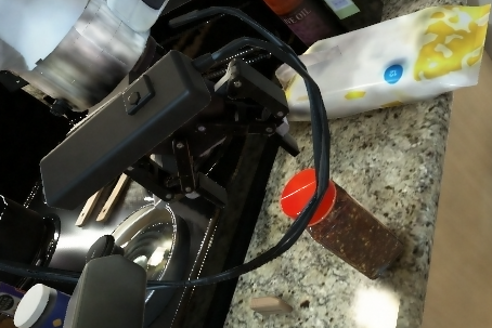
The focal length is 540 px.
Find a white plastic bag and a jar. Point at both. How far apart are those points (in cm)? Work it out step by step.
White plastic bag: pixel (450, 52), depth ≈ 69.2 cm
Jar: pixel (344, 234), depth ≈ 56.1 cm
Difference across the image ≈ 25.2 cm
Depth difference = 69.2 - 56.1 = 13.1 cm
Distance = sqrt(difference across the image^2 + depth difference^2) = sqrt(25.2^2 + 13.1^2) = 28.4 cm
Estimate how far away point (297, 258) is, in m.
0.714
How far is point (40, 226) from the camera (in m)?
1.074
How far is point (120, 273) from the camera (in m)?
0.275
